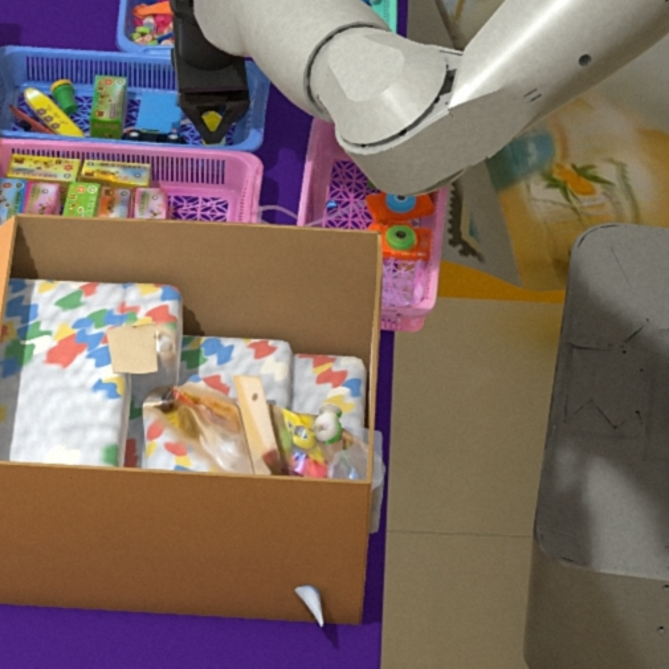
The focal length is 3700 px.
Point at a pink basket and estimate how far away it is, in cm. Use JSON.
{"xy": [249, 166], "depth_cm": 352.3}
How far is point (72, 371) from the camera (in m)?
3.239
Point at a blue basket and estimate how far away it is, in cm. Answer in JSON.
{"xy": [13, 80], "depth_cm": 368.1}
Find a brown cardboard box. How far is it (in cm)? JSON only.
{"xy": [244, 539], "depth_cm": 311.2}
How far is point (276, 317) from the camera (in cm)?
334.4
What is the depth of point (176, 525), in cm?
310.8
